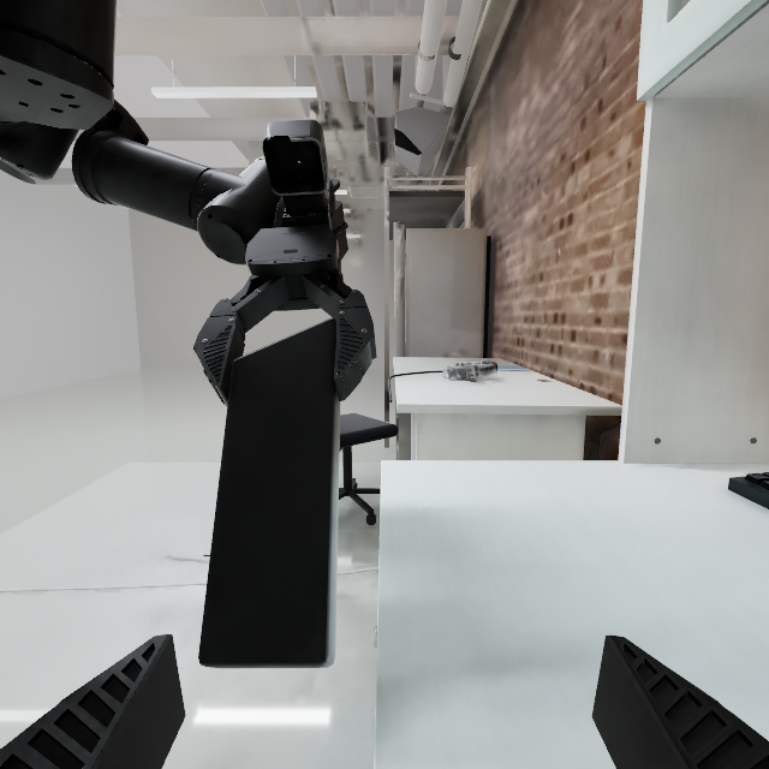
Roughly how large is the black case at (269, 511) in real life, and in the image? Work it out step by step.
Real size ~ 21.3 cm
Edge pixels: (266, 667), (273, 342)
Apparent size = sqrt((273 - 266)**2 + (667 - 342)**2) = 325 px
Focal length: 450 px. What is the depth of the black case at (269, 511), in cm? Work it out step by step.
Depth = focal length * real size / apparent size = 450 * 21.3 / 325 = 29.5 cm
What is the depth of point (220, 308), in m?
0.374
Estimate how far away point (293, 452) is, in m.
0.298
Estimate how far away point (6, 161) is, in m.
0.470
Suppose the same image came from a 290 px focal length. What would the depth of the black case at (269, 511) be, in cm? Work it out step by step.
Depth = focal length * real size / apparent size = 290 * 21.3 / 325 = 19.0 cm
